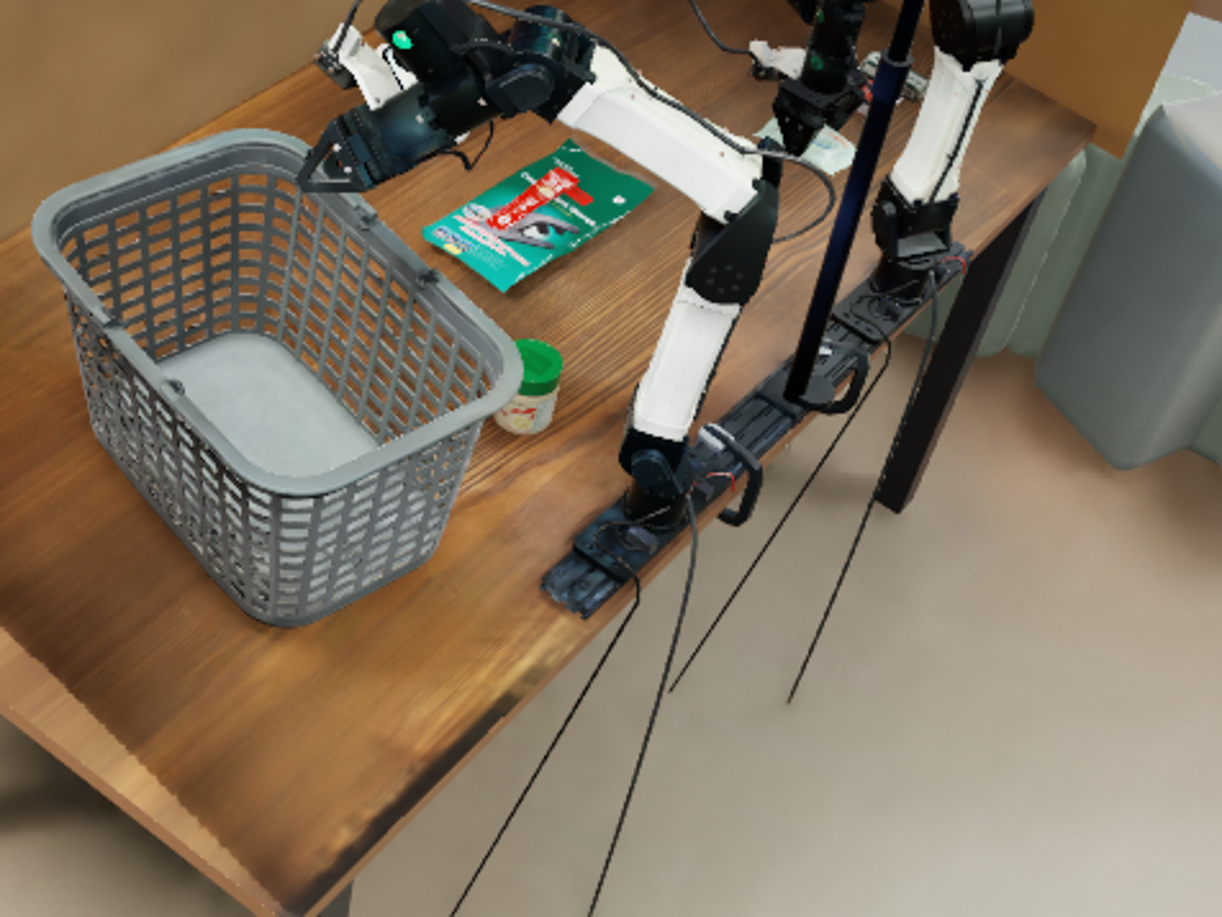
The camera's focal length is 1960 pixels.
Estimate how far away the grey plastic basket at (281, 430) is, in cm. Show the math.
Real size ~ 47.7 cm
Edges: (82, 179), (441, 538)
Apparent size = sqrt((441 - 82)**2 + (538 - 179)**2) = 508 px
Depth = focal length * real size / apparent size = 1960 * 47.7 / 508 = 184.0 cm
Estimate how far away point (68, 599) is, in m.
1.869
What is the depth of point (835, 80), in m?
2.358
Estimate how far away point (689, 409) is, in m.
1.892
